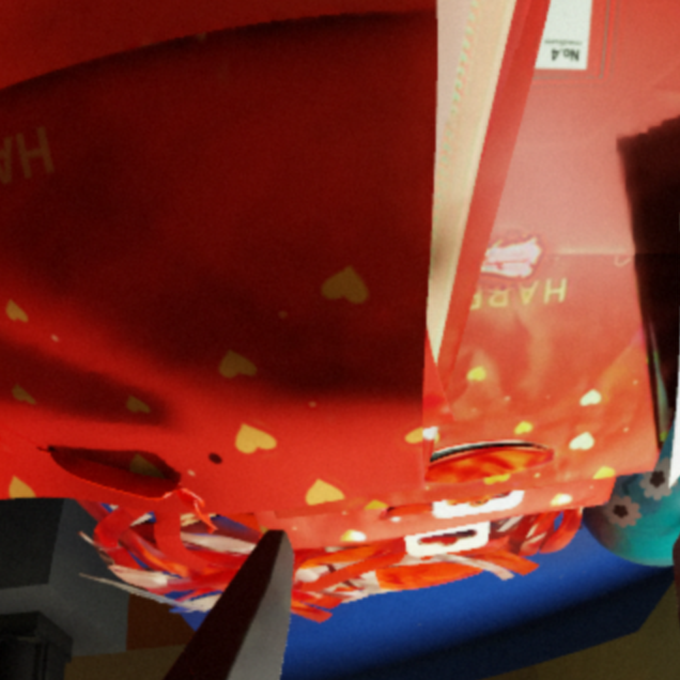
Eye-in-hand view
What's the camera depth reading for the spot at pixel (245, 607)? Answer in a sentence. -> Its depth is about 9.7 cm.
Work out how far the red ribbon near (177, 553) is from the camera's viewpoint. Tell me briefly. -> 31.9 cm or so.
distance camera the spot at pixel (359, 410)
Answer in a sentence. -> It's roughly 13.4 cm from the lens.
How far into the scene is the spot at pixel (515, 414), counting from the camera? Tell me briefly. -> Roughly 23.5 cm.
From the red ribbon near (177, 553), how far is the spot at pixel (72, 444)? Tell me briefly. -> Estimated: 18.6 cm.
